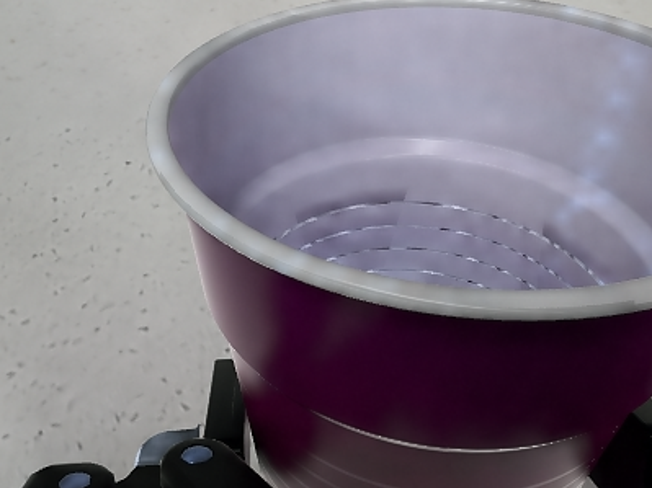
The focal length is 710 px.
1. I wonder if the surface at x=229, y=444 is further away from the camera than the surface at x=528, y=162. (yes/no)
No.
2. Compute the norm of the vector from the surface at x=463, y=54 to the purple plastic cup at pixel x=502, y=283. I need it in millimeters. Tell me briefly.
Looks like 53 millimeters.
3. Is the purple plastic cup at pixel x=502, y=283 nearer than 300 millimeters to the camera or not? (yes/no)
Yes.
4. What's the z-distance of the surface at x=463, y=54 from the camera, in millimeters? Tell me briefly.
Estimated at 146 millimeters.
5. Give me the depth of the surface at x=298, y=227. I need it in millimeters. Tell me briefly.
Roughly 156 millimeters.
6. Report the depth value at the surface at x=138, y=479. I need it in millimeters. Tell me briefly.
It's about 115 millimeters away.
